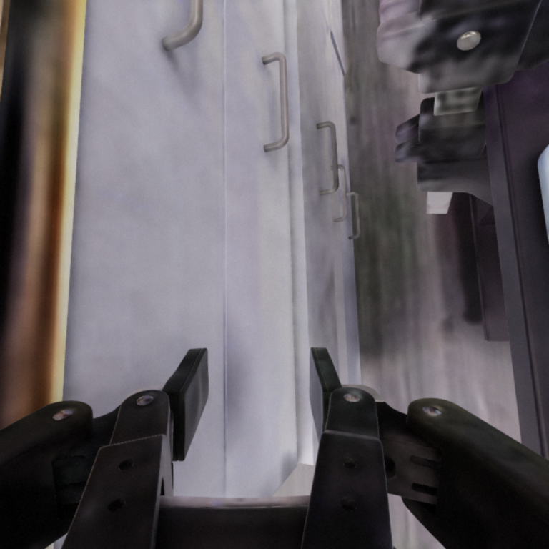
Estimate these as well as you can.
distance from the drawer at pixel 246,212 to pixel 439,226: 0.674m
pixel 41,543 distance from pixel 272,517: 0.057m
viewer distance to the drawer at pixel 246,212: 0.284m
